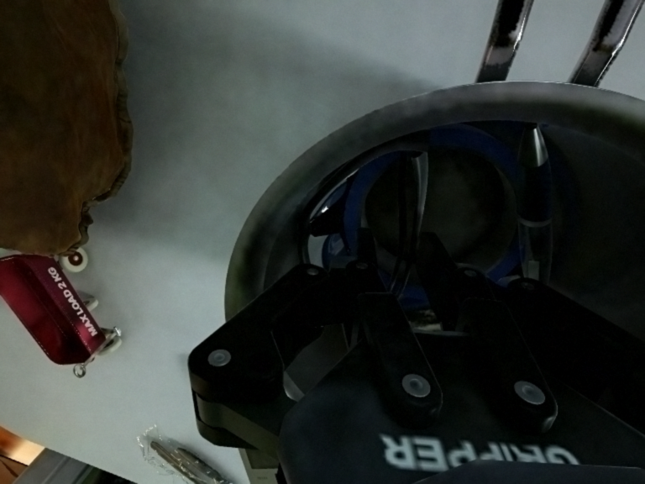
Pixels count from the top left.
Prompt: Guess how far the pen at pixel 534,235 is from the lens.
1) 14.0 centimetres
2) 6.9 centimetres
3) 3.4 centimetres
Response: 1

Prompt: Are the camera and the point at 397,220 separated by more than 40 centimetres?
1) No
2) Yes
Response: 1

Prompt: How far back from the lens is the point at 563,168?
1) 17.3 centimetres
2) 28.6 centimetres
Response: 1

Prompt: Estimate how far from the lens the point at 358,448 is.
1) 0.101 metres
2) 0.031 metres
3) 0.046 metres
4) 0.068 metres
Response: 4

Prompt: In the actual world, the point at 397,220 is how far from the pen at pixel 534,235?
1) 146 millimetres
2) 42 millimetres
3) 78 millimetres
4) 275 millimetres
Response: 3

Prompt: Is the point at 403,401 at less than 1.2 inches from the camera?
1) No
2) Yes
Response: 1

